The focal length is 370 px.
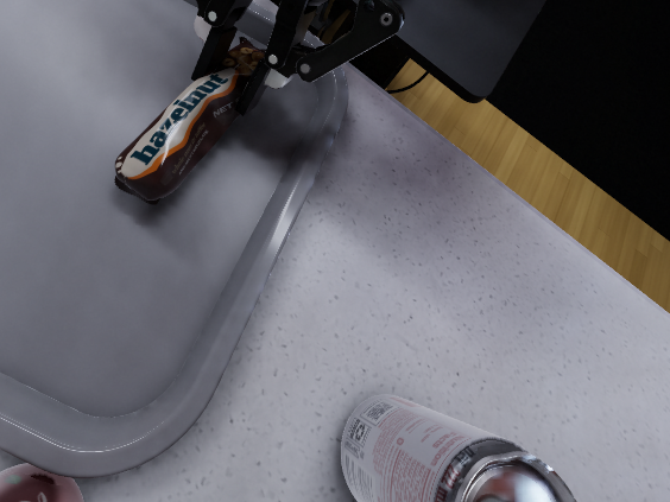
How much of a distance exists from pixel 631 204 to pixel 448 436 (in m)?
1.940

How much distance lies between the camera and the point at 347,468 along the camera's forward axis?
0.742 feet

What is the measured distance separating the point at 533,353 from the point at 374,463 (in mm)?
162

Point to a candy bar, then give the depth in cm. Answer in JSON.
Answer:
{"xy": [171, 137], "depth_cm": 18.1}

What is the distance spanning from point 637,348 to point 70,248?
40.9 centimetres

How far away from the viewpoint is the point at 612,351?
0.328 metres

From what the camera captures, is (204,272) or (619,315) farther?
(619,315)

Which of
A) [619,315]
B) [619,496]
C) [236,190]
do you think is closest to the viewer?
[236,190]

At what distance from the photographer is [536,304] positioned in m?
0.312

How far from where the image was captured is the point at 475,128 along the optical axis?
1486 mm

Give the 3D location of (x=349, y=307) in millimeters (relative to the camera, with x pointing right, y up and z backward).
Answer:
(6, -31, -258)

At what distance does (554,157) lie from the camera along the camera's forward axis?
1601 millimetres

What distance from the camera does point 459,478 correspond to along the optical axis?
15.8 cm

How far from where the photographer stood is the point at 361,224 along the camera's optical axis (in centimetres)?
27.0

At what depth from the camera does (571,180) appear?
1607 millimetres

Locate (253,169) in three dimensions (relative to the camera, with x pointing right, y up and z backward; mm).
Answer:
(-59, 60, -243)

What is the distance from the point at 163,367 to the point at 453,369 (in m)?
0.183

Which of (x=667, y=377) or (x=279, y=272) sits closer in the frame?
(x=279, y=272)
